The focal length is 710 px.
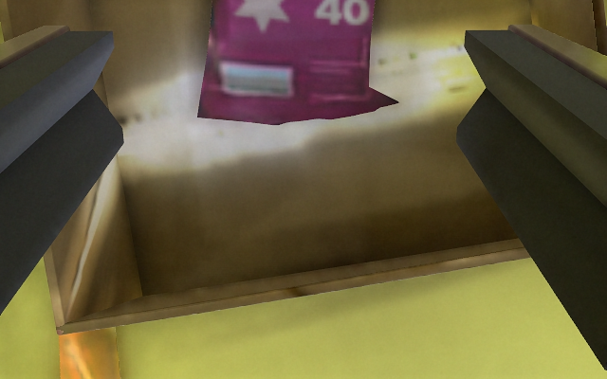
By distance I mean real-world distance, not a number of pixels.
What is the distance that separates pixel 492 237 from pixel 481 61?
75mm

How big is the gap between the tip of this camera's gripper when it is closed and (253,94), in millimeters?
44

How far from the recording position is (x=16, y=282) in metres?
0.08

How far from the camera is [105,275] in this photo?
0.522 feet

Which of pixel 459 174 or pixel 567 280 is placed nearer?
pixel 567 280

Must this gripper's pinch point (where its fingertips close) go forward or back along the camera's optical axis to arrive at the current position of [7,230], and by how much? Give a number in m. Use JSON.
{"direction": "back", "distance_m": 0.048}

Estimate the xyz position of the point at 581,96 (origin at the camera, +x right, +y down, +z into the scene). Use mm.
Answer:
(31, -11, 79)

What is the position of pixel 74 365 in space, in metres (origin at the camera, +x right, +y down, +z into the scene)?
(-0.059, 0.045, 0.182)

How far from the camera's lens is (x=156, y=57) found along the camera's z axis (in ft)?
0.58

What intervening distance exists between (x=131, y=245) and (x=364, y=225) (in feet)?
0.19

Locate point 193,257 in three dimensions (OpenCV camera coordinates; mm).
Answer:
(-28, 17, 179)

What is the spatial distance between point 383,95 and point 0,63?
100mm

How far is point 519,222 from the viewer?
0.298 ft

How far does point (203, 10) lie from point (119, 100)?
0.101 ft

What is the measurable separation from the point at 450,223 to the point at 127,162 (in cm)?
8.2

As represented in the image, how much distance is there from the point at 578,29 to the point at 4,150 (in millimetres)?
106

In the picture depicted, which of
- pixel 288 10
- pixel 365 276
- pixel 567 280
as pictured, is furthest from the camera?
pixel 288 10

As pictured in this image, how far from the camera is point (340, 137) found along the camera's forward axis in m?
0.17

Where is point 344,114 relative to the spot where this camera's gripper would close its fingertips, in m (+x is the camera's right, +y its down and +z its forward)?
(0.013, 0.001, 0.045)

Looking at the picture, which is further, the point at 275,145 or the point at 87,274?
the point at 275,145

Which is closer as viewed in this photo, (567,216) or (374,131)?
(567,216)

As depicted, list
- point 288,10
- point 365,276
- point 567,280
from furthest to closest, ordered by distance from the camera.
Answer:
point 288,10 → point 365,276 → point 567,280

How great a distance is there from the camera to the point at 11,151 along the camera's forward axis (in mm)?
84

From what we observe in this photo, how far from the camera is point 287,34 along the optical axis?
0.17m

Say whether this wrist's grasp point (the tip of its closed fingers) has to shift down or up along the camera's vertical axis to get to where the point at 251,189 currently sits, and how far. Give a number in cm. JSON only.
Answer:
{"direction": "down", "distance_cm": 2.0}

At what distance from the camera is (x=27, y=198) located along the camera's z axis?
0.287ft

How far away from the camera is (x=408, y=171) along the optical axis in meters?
0.17
